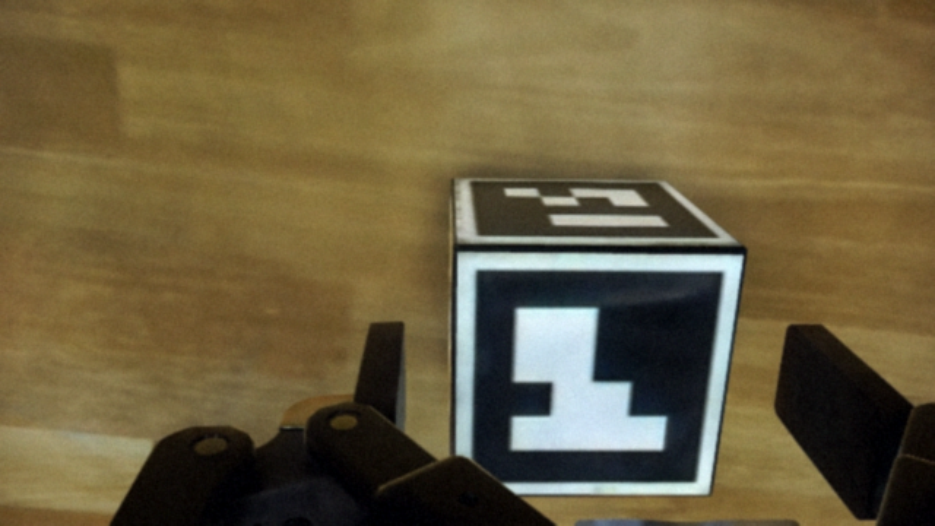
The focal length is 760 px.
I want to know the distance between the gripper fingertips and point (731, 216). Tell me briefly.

My estimate: 60 mm.

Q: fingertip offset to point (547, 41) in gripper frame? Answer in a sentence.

It's 6 mm to the left, 63 mm up and 37 mm forward.

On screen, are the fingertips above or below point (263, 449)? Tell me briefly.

The fingertips appear above point (263, 449) in the picture.

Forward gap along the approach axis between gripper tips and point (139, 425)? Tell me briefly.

37 mm ahead.

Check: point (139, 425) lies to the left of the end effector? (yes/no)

yes

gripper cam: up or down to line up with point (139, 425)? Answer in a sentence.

Shift down, then it points at point (139, 425).

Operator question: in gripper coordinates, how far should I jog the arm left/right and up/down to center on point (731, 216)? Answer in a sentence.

Aligning the claw with point (731, 216) in the gripper frame takes 44 mm to the right and 19 mm up.

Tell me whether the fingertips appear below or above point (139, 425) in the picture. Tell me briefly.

In the picture, the fingertips are above point (139, 425).

